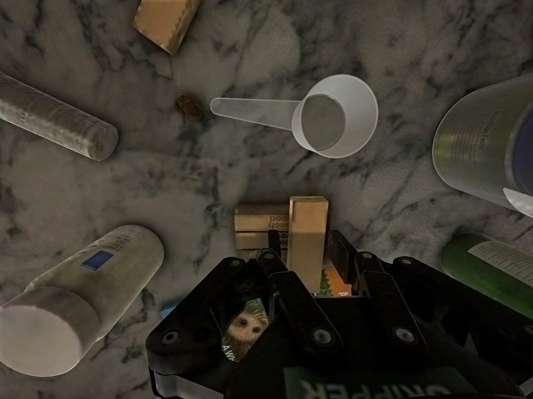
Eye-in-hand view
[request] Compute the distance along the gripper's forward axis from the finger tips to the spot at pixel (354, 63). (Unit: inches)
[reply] Something like 1.3 in.
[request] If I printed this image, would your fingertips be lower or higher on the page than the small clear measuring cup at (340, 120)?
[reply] The fingertips are lower in the image.
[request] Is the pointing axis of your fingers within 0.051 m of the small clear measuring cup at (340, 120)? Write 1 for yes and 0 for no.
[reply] 0
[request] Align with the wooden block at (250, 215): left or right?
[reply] Easy: left.
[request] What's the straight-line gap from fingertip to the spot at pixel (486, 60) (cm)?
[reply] 19.7 cm away.
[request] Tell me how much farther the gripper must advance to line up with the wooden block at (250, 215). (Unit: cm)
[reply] 0.7 cm or so.
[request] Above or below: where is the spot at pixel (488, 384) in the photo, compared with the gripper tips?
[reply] The spot at pixel (488, 384) appears below the gripper tips in the photo.
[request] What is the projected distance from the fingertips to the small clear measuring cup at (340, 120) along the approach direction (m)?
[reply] I'd say 0.030 m.
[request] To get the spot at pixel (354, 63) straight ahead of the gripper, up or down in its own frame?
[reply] It's up.
